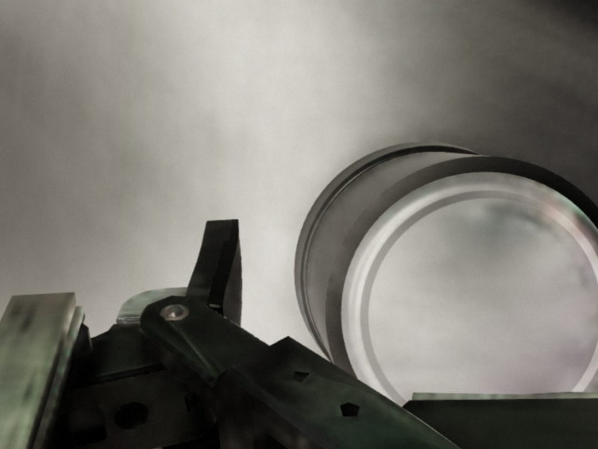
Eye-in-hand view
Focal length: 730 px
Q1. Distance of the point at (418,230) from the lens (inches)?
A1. 5.5 inches

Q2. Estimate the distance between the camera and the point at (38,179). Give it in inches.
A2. 8.3 inches

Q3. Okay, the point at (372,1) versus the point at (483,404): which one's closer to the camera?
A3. the point at (483,404)

